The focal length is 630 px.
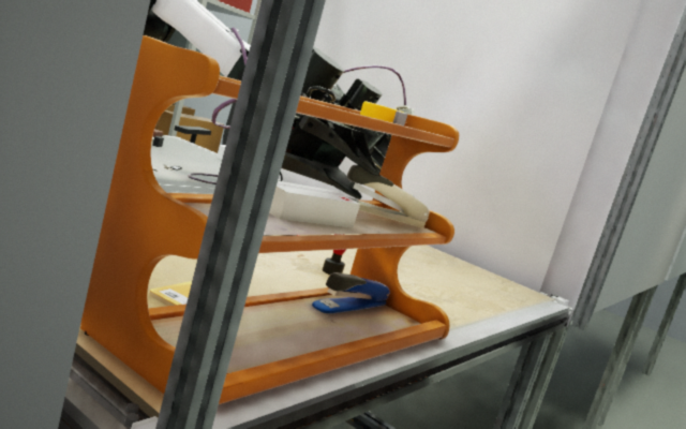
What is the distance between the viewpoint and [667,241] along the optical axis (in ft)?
7.359

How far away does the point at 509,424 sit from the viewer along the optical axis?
4.957 feet

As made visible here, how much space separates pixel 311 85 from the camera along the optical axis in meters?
0.914

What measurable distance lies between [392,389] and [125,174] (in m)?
0.452

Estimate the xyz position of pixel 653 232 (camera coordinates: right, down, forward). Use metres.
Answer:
(0.965, 0.055, 1.945)

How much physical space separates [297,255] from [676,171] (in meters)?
1.343

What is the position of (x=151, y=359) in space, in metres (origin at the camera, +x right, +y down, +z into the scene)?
(-0.179, 0.136, 0.586)

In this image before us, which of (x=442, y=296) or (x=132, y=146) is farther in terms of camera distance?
(x=442, y=296)

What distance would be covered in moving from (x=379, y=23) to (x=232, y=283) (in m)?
1.486

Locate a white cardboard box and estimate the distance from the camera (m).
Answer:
[307, 208], 0.740 m

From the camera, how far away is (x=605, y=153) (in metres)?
1.430

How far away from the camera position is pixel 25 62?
306 millimetres

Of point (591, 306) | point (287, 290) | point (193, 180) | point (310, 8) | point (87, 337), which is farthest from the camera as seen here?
point (193, 180)

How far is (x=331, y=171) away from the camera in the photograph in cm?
89.2

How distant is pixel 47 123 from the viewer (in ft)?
1.065

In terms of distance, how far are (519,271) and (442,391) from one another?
126.6 centimetres

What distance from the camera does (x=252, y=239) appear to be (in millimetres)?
441

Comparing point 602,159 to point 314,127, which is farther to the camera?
point 602,159
